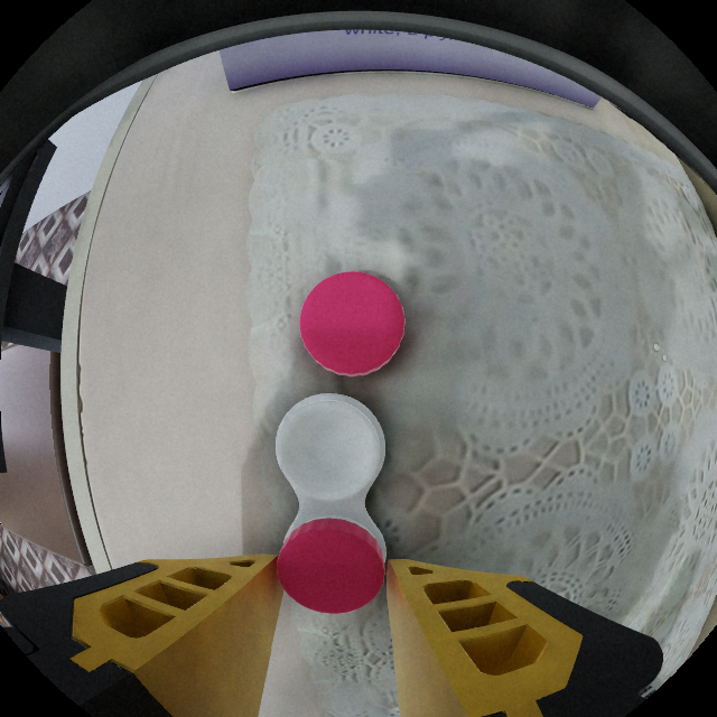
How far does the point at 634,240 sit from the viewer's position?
0.303 feet

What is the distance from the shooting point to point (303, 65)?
0.096 m

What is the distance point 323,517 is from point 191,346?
6.5 cm

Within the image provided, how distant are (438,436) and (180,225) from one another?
0.114 m

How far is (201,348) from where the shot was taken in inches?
3.44

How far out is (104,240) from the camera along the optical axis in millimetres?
93

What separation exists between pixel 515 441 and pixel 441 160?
0.101m

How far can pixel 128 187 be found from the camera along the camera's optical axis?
0.096 meters

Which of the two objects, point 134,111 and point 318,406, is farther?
point 134,111

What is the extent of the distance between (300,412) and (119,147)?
0.175m

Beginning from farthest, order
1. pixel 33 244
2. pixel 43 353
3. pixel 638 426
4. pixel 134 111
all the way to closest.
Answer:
pixel 33 244 → pixel 43 353 → pixel 134 111 → pixel 638 426

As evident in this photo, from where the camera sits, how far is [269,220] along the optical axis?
91mm

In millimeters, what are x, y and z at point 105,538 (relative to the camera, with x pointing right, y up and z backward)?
(-101, -72, -78)

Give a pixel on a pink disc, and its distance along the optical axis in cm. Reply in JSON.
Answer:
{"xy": [333, 550], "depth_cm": 6.4}

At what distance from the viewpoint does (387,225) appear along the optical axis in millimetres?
91

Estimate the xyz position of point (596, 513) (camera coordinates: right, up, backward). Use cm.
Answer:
(8.7, -5.7, -7.9)

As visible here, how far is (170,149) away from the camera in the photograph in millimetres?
99

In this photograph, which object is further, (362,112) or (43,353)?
(43,353)
